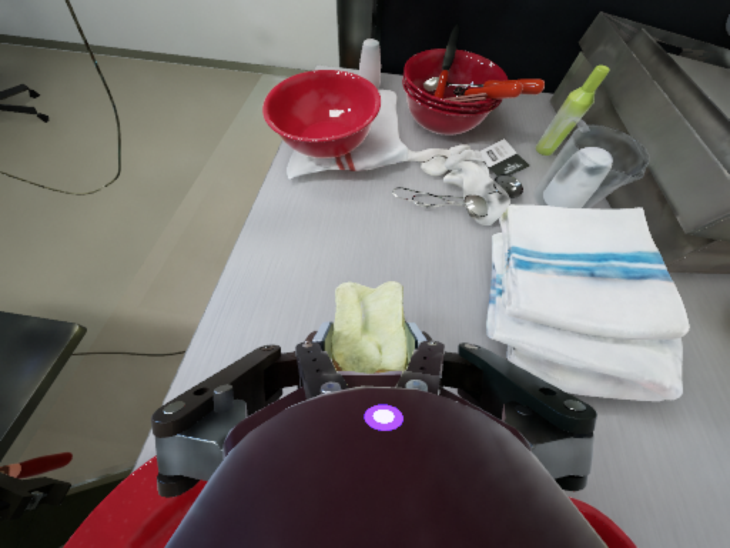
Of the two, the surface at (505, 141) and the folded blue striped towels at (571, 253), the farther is the surface at (505, 141).
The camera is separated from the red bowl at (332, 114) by 43.2 cm.
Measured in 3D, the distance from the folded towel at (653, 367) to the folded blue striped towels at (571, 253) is 12.1 cm.
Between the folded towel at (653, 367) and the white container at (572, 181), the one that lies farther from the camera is the white container.
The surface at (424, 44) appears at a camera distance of 51.0 cm.
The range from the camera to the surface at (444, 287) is 31.0 cm.
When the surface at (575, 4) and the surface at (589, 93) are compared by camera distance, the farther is the surface at (575, 4).
